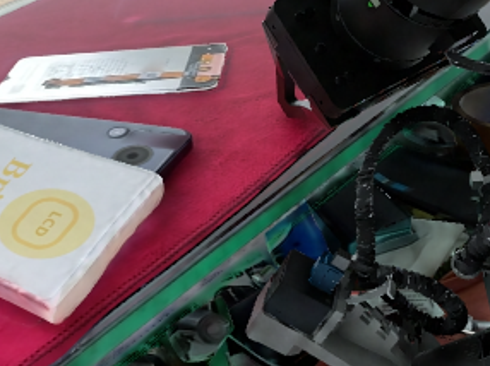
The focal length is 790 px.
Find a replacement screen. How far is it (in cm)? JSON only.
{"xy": [196, 64], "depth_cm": 56.0}
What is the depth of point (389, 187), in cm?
76.6
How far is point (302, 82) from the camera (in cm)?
39.5
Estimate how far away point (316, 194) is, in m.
0.734
